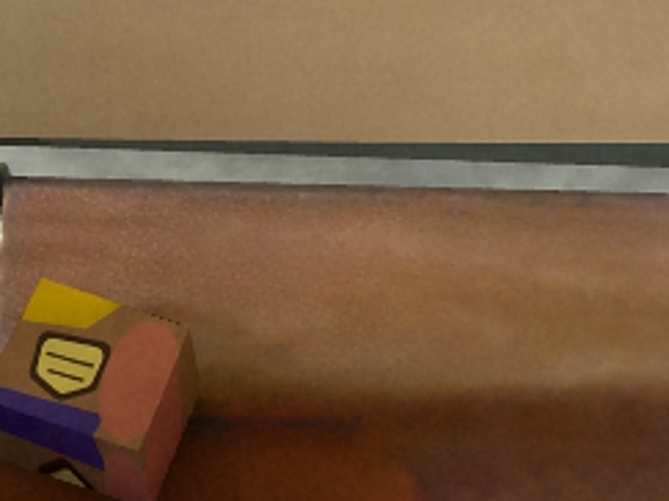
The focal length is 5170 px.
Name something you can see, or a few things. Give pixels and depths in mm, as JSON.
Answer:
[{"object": "small box", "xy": [70, 353], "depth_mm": 2596}]

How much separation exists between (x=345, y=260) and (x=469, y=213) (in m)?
0.070

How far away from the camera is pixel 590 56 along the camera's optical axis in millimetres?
1909

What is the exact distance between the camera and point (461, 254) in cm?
269.4

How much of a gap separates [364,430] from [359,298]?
0.248 ft

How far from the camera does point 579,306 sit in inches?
105.40

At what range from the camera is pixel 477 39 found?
1893mm

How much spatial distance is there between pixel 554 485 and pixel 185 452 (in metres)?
0.190

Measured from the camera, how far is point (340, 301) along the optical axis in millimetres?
2685

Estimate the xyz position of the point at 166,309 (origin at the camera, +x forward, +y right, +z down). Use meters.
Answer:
(2.687, -0.087, 0.031)

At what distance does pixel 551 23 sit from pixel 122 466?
0.771 metres

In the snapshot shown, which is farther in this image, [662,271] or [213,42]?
[662,271]

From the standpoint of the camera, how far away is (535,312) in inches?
105.39

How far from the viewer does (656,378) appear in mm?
2657

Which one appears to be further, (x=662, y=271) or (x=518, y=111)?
(x=662, y=271)

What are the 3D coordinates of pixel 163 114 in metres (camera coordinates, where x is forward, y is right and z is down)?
(1.987, -0.065, -0.052)

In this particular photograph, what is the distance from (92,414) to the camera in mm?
2580
